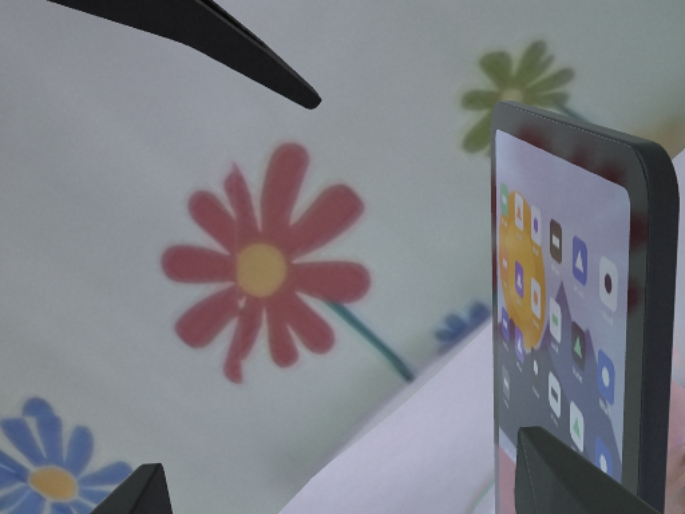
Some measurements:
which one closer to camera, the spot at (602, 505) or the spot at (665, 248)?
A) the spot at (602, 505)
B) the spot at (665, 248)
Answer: A) the spot at (602, 505)
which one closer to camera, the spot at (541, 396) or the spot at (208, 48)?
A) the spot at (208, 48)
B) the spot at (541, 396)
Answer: A) the spot at (208, 48)
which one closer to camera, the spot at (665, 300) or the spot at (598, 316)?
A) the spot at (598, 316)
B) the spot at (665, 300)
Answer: B) the spot at (665, 300)
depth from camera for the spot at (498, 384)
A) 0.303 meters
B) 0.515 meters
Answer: A) 0.303 meters
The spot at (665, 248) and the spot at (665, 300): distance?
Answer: 0.011 meters
